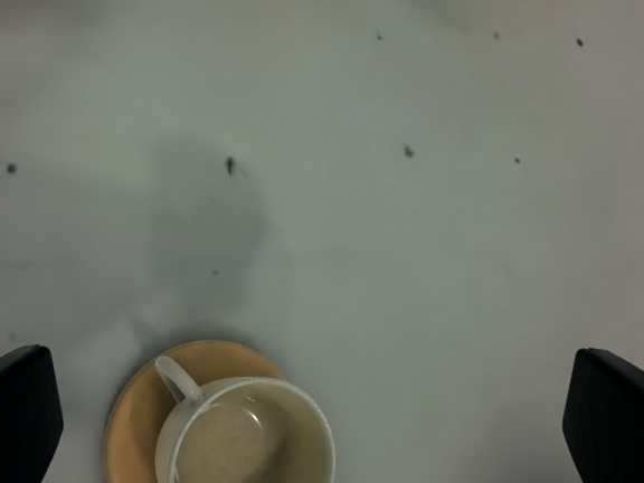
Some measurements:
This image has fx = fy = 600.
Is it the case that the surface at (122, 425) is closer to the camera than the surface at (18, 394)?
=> No
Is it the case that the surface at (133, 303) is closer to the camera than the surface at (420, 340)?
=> Yes
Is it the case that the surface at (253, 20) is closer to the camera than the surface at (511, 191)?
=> Yes
